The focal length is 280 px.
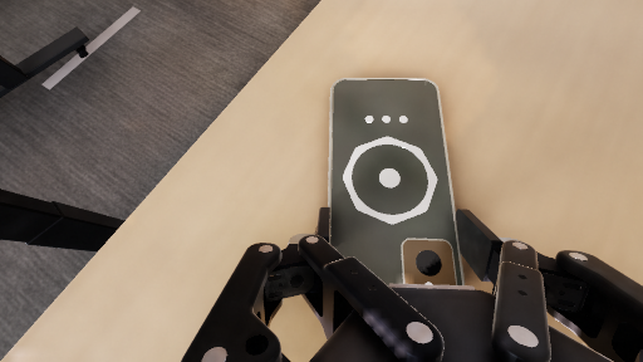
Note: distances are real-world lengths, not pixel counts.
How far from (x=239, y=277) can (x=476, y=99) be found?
19.7 centimetres

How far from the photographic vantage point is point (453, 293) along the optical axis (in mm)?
92

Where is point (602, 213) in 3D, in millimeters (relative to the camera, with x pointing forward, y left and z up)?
(171, -172, -20)

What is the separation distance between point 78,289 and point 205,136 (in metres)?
0.118

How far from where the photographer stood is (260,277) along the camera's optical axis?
0.096m

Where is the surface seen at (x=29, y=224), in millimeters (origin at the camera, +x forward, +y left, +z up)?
(510, 534, -79)

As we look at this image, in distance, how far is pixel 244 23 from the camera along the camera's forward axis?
120.5 cm

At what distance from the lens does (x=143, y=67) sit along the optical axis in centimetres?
113.9

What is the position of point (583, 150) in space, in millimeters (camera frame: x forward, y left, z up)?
(185, -174, 20)

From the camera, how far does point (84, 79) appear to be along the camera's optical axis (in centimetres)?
112.6

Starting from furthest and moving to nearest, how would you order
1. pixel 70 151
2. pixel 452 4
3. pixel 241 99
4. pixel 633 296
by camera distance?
pixel 70 151, pixel 452 4, pixel 241 99, pixel 633 296

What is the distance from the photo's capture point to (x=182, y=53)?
3.799ft

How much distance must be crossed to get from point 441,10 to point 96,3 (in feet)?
5.497

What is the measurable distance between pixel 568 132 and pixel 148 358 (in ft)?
0.966

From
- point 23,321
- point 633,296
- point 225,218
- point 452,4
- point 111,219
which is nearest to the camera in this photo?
point 633,296

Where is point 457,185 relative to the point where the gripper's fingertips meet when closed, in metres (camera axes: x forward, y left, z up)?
(0.009, -0.047, 0.019)

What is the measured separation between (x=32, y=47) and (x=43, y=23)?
136mm

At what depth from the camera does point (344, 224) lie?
160 millimetres

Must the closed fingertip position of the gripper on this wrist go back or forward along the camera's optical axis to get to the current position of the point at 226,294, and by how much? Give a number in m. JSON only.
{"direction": "back", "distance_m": 0.083}

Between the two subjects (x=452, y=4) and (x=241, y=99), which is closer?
(x=241, y=99)

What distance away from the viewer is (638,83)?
20.1cm

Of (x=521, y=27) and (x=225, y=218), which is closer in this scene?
(x=225, y=218)

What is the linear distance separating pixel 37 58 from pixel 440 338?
5.231 feet

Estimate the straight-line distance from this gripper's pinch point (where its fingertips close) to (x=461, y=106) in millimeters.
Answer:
100

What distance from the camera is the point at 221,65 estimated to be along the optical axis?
1.130 meters

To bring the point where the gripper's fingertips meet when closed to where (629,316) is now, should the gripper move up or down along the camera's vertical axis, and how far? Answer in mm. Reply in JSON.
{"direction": "down", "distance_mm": 20}

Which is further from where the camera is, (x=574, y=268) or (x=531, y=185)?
(x=531, y=185)
